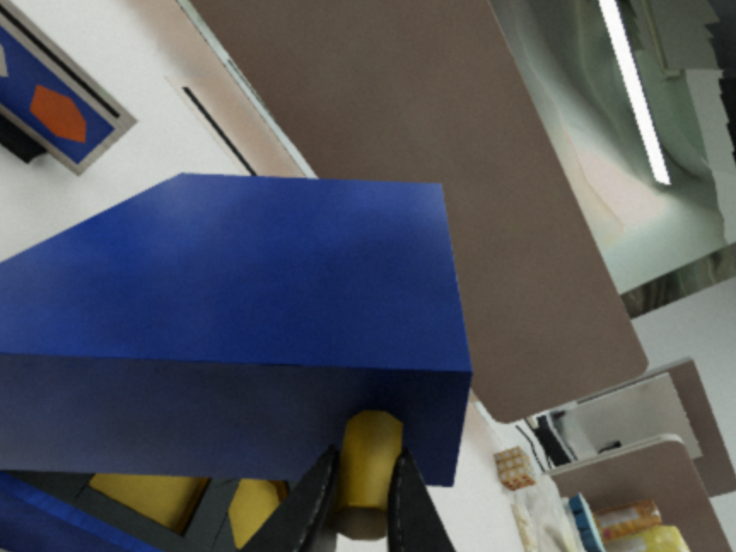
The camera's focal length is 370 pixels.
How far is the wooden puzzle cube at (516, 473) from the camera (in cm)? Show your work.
Real size: about 7.7 cm
Endpoints: (508, 449), (521, 488)
Size in the image = sqrt((521 - 508)^2 + (488 - 449)^2) = 41 px
Depth = focal length * real size / size in the image = 370 * 7.7 / 41 = 69.5 cm
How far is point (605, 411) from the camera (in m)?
1.08
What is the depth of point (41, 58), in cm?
21.3
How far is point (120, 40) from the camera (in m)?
0.37
